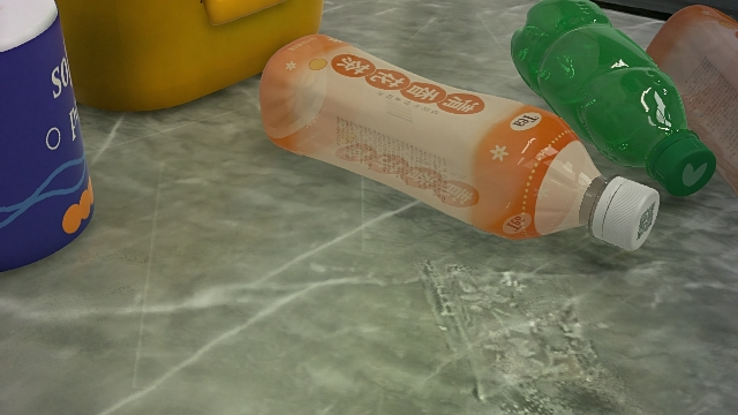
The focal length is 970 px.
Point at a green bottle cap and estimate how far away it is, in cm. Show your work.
Position in the image: (688, 161)
Endpoints: (664, 188), (706, 146)
Size in the image = √((706 - 664)² + (188 - 146)²) = 59 px
Real size ≈ 2.9 cm
Distance from the camera = focal length × real size / size in the image = 970 × 2.9 / 59 = 47.7 cm
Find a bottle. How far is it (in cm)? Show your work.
Position in the image: (301, 85)
Endpoints: (418, 199), (458, 88)
Size in the image = √((458 - 418)² + (199 - 88)²) = 118 px
Real size ≈ 6.0 cm
Distance from the camera = focal length × real size / size in the image = 970 × 6.0 / 118 = 49.3 cm
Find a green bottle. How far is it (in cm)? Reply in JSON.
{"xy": [645, 99], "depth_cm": 50.7}
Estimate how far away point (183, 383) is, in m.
0.395
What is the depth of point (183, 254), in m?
0.470
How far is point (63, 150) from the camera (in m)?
0.452
